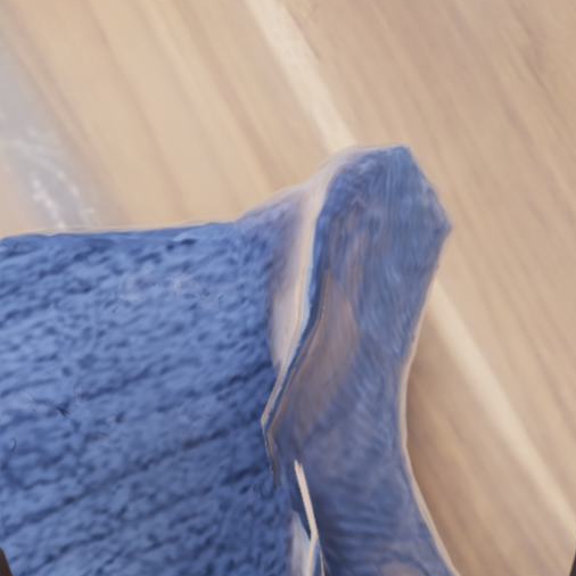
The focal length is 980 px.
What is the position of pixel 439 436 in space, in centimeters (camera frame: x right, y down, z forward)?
(5.1, 5.0, 32.4)

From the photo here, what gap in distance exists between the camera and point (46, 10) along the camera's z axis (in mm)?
331

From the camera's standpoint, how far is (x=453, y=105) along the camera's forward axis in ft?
1.188

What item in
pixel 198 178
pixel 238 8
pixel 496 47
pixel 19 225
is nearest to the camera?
pixel 19 225

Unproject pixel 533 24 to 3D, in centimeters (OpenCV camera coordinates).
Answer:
(9.5, -10.1, 38.2)

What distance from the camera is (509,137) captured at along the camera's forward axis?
364mm

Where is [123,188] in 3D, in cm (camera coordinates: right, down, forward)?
(-5.3, -3.2, 32.0)

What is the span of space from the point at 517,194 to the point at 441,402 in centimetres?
8.5

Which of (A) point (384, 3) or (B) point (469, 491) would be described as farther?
(A) point (384, 3)

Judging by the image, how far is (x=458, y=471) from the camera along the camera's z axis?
0.322m

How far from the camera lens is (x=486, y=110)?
36.5 cm

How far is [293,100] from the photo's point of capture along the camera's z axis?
0.345m

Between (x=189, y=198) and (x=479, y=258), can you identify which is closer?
(x=189, y=198)

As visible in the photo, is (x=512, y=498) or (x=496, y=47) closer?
(x=512, y=498)

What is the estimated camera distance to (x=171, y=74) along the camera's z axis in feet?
1.103

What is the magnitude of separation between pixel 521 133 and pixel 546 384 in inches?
3.73

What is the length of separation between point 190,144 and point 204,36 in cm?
4.1

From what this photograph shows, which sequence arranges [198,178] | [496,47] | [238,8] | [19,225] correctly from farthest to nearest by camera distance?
[496,47], [238,8], [198,178], [19,225]

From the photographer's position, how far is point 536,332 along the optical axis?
0.344 meters

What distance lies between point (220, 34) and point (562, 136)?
0.133 m

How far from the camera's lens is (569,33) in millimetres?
385

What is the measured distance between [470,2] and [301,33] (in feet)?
0.233
